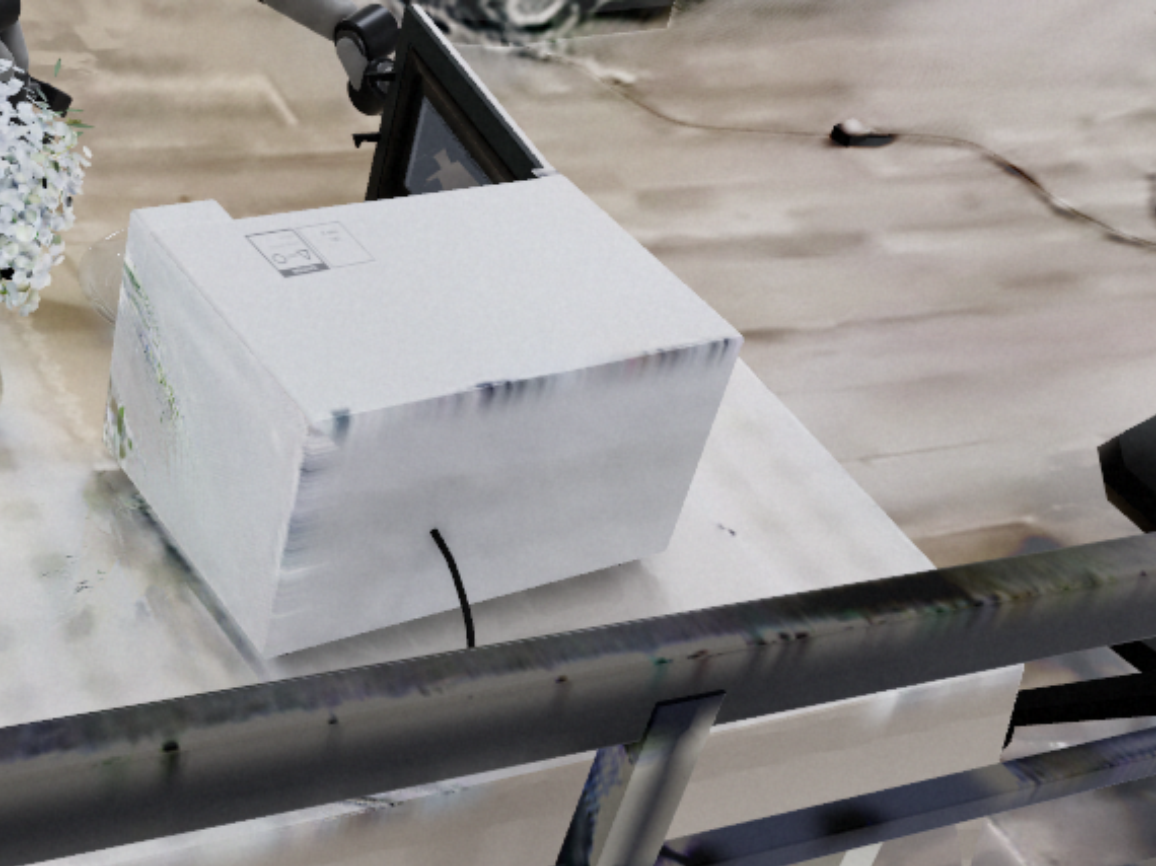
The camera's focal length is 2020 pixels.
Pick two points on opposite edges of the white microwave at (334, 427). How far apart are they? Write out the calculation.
Physical size ≈ 49.3 cm
Opposite edges: (178, 545), (612, 221)
Size in the image = √((612 - 178)² + (545 - 221)²) = 542 px
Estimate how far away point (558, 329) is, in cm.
168.2
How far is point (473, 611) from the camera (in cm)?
179.8
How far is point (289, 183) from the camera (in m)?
3.866
